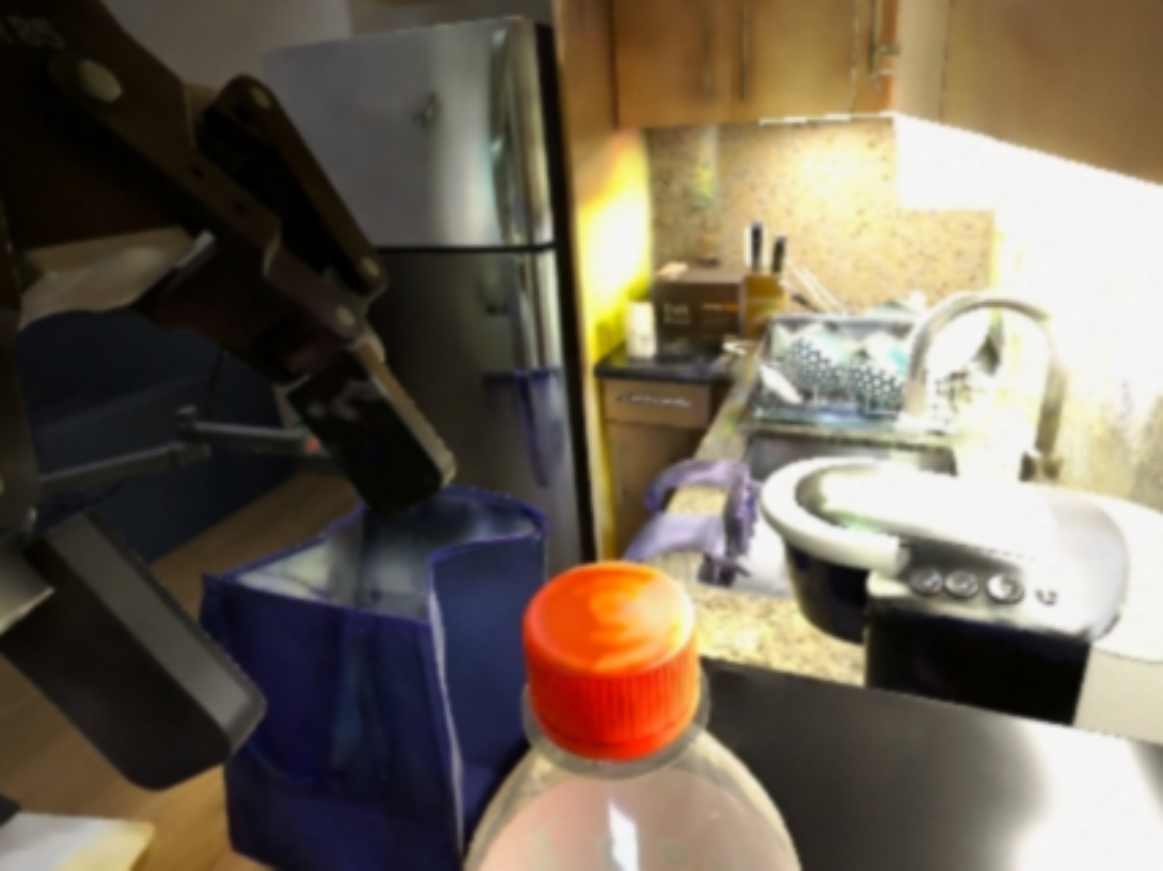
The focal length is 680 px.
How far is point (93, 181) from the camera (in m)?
0.110
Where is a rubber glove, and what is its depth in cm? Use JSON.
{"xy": [742, 499], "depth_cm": 118.8}
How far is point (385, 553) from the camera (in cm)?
96.2
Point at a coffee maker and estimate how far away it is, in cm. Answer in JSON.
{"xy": [1009, 581], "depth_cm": 42.6}
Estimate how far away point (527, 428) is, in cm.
177.1
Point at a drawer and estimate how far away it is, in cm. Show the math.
Pixel: (671, 406)
Edges: (605, 400), (710, 407)
Span in the image = √((710 - 605)² + (407 - 400)²) = 105 px
Real span ≈ 28.9 cm
Depth = focal length × real span / span in the image = 680 × 28.9 / 105 = 187.2 cm
